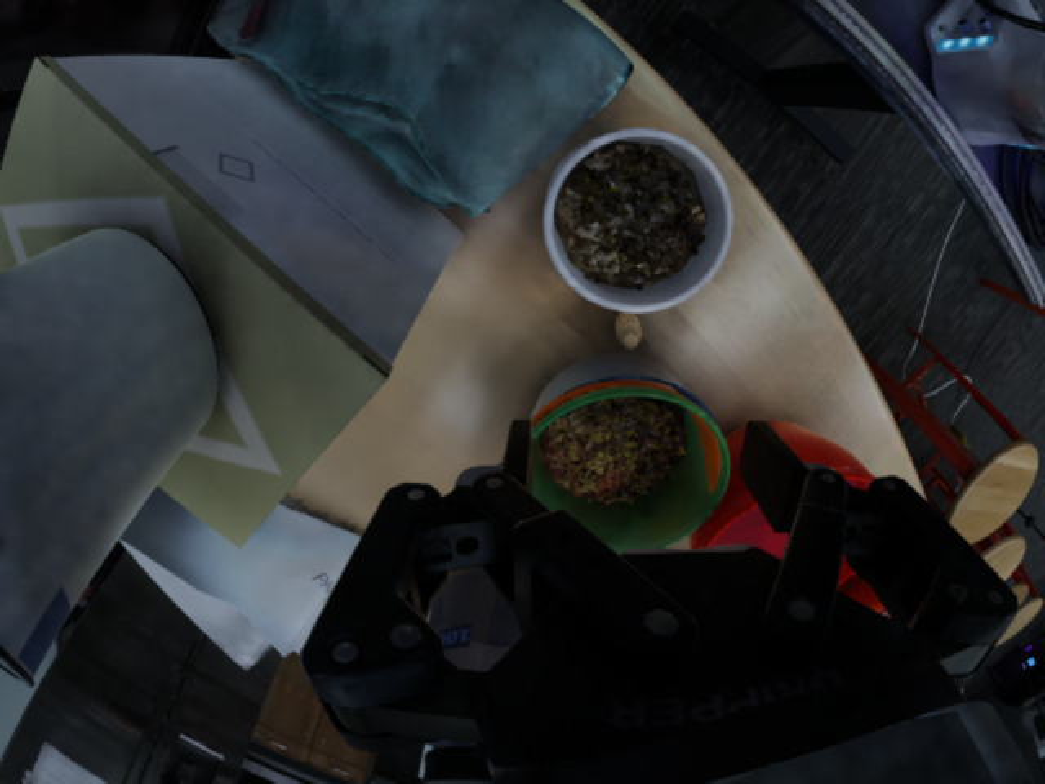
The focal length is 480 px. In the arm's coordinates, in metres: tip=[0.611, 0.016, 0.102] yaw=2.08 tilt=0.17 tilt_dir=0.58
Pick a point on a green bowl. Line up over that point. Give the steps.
Green bowl: pixel (591, 387)
Where the gripper would land: (603, 309)
Gap right in the image ≈ -0.011 m
Gap up in the image ≈ -0.019 m
Image right, in the arm's axes = (cos(yaw), sin(yaw)) = (cos(2.08), sin(2.08)) = (-0.487, 0.873)
Image up, in the arm's axes = (-sin(yaw), cos(yaw)) = (-0.873, -0.487)
Move = gap right × image right + gap up × image up = -0.011 × (-0.487, 0.873) + (-0.019) × (-0.873, -0.487) = (0.022, 0.000) m
New position = tip + move = (0.611, 0.016) + (0.022, 0.000) = (0.633, 0.016) m
Distance to move = √(0.022² + 0.000²) = 0.022 m
Lined up to begin with (within 0.02 m)? 0.022 ≥ 0.02, so no
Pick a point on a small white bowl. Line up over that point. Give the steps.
Small white bowl: pixel (637, 304)
Where the gripper would land: (603, 309)
Gap right in the image ≈ 0.009 m
Gap up in the image ≈ 0.024 m
Image right, in the arm's axes = (cos(yaw), sin(yaw)) = (cos(2.08), sin(2.08)) = (-0.487, 0.873)
Image up, in the arm's axes = (-sin(yaw), cos(yaw)) = (-0.873, -0.487)
Move = gap right × image right + gap up × image up = 0.009 × (-0.487, 0.873) + 0.024 × (-0.873, -0.487) = (-0.025, -0.004) m
New position = tip + move = (0.611, 0.016) + (-0.025, -0.004) = (0.586, 0.012) m
Distance to move = √((-0.025)² + (-0.004)²) = 0.025 m
Lined up to begin with (within 0.02 m)? 0.025 ≥ 0.02, so no
